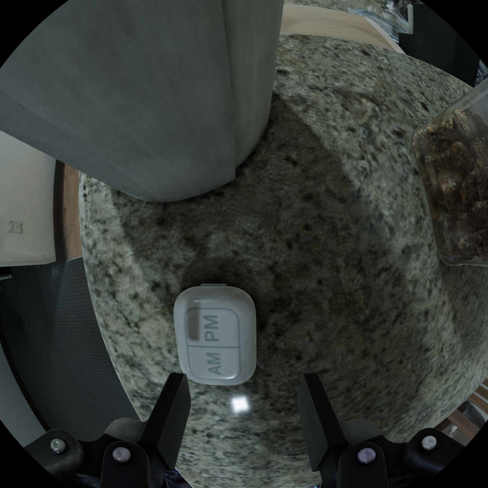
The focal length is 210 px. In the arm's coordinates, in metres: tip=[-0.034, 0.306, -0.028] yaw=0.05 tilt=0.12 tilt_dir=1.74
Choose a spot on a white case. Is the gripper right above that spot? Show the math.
White case: at (211, 313)
Where the gripper would land: (245, 363)
Gap right in the picture ≈ -0.017 m
Gap up in the picture ≈ 0.029 m
Picture right, in the arm's axes = (cos(yaw), sin(yaw)) = (cos(0.05), sin(0.05)) = (0.999, 0.050)
Picture up, in the arm's axes = (-sin(yaw), cos(yaw)) = (-0.050, 0.999)
Move = gap right × picture right + gap up × picture up = -0.017 × (0.999, 0.050) + 0.029 × (-0.050, 0.999) = (-0.018, 0.028) m
New position = tip + move = (-0.034, 0.306) + (-0.018, 0.028) = (-0.052, 0.334) m
Distance to move = √((-0.018)² + 0.028²) = 0.033 m
Lined up (within 0.02 m)? 0.033 ≥ 0.02, so no
